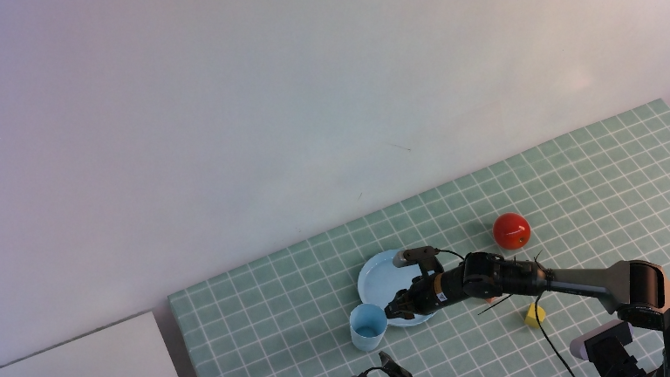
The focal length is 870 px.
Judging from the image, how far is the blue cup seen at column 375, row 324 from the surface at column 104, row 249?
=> 0.55 m
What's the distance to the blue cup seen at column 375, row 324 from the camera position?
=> 1.75 m
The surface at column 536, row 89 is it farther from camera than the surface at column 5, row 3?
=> Yes
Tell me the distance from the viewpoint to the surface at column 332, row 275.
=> 1.84 m
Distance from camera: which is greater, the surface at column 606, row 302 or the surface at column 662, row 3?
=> The surface at column 662, row 3
